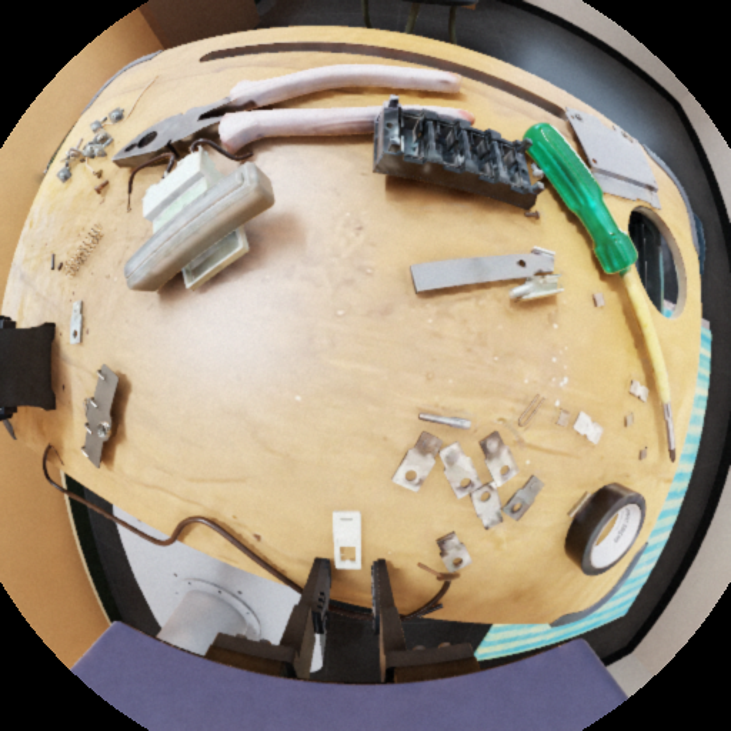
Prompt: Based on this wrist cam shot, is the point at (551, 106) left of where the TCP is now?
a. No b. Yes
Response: a

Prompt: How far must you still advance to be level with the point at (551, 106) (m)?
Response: 0.007 metres

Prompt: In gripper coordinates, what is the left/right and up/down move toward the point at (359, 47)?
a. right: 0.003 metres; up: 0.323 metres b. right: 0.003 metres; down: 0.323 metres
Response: a

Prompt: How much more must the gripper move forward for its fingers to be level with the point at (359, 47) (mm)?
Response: 7 millimetres

